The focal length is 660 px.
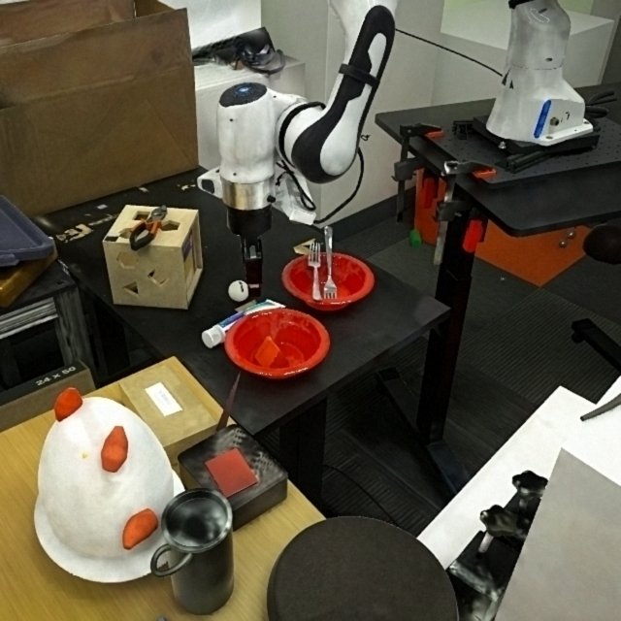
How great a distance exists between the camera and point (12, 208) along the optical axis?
131.9 centimetres

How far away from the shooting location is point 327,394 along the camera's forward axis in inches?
43.98

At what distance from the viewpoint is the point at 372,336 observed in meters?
1.217

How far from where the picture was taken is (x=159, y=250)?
1.192 meters

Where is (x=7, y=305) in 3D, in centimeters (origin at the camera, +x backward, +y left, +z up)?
(-112.5, 51.3, 0.9)

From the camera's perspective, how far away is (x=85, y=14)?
5.361 ft

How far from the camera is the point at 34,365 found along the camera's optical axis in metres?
2.216

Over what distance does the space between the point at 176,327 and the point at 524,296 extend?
5.850ft

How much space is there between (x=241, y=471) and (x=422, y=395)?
1062mm

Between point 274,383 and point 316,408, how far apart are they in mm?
259

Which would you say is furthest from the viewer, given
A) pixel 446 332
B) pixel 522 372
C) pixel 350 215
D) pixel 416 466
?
pixel 350 215

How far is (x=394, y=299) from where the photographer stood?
1.310 metres

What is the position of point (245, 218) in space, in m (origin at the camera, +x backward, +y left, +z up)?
(-1.068, 0.104, 0.147)

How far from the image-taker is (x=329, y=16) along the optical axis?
229.5cm

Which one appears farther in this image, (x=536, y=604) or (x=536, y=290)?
(x=536, y=290)

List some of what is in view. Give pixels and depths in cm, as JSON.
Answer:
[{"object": "red bowl", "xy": [296, 343], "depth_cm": 118.2}, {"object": "white plush toy", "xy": [98, 442], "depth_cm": 70.1}, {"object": "black box", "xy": [230, 447], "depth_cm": 90.2}, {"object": "dark metal cup", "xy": [205, 509], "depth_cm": 73.8}, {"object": "wooden shape sorter cube", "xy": [183, 230], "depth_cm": 122.9}]

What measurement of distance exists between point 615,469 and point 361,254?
2.302 meters

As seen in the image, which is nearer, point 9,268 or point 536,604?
point 536,604
